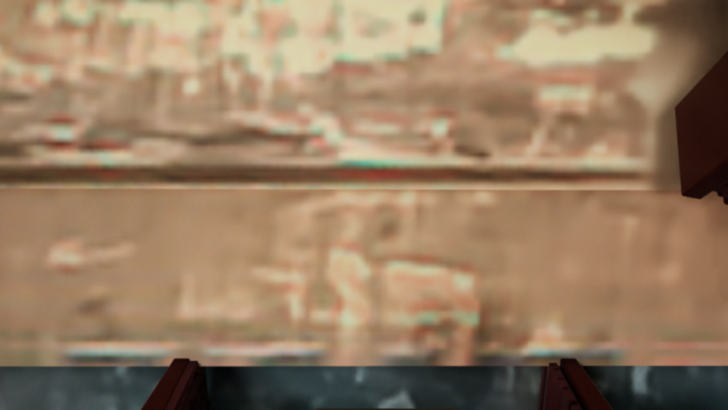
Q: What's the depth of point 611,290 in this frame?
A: about 5.9 inches
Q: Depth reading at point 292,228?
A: about 5.8 inches
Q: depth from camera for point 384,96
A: about 5.7 inches
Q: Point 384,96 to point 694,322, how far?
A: about 3.9 inches
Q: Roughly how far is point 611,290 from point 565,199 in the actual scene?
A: about 1.1 inches
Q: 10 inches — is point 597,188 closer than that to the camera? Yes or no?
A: yes
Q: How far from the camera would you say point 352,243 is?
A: about 5.9 inches
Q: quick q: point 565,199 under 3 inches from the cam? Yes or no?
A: no
